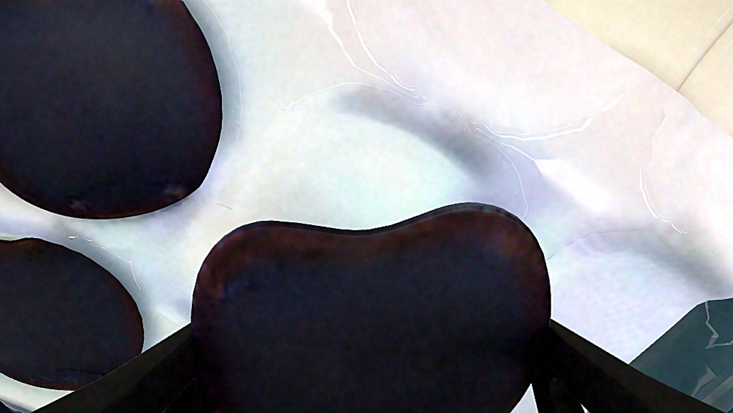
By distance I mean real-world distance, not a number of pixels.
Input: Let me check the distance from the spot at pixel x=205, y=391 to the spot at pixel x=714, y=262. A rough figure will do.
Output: 6 inches.
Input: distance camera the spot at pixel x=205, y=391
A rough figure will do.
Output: 4 inches.
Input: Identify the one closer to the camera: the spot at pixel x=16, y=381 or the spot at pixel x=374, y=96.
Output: The spot at pixel x=374, y=96.
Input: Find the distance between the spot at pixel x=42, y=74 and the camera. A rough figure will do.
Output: 5 inches.
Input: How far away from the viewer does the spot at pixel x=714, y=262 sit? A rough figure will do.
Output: 6 inches.
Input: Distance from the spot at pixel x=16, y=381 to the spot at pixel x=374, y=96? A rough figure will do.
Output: 8 inches.
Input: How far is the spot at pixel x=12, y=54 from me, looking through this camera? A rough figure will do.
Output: 5 inches.
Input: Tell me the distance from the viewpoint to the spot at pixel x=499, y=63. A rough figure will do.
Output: 6 inches.
